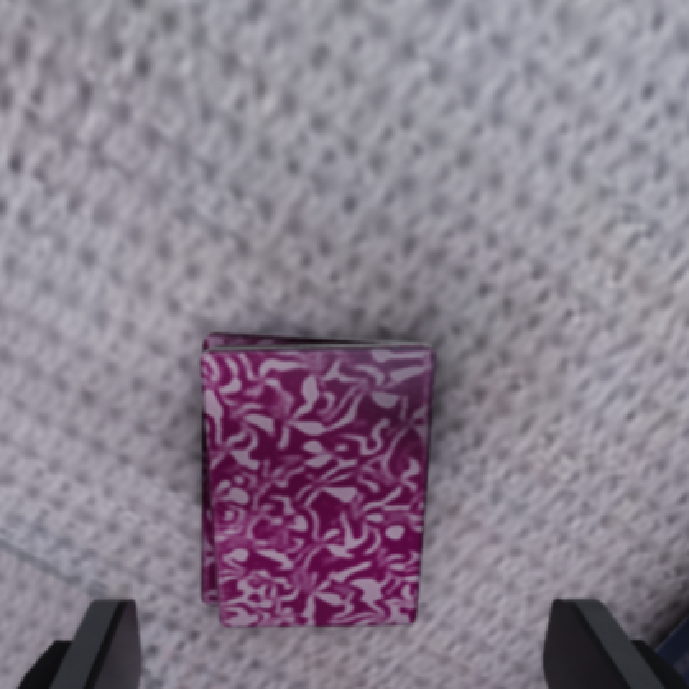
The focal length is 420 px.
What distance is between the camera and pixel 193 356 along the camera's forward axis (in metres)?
0.105

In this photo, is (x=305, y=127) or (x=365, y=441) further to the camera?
(x=365, y=441)

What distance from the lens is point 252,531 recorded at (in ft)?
0.401

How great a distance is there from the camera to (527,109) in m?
0.090

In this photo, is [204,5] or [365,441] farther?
[365,441]

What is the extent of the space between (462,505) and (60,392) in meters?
0.115

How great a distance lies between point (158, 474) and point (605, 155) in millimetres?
139

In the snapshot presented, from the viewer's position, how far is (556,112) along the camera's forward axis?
0.298 feet

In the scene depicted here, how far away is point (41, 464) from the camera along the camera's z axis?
113mm

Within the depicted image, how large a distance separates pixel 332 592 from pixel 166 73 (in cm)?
14.2

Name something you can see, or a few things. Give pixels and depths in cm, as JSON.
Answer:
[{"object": "pink packet", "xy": [296, 421], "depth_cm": 10.9}]

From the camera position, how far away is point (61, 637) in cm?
14.0

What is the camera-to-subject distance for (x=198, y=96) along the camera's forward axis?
0.257 ft

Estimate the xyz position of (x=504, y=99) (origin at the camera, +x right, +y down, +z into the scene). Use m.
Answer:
(0.034, -0.056, 0.088)

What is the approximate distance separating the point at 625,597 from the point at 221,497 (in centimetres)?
12.8

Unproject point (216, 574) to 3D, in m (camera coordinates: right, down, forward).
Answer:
(-0.039, 0.060, 0.127)

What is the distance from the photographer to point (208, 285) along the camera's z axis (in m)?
0.097

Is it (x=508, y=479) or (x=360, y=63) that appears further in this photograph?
(x=508, y=479)
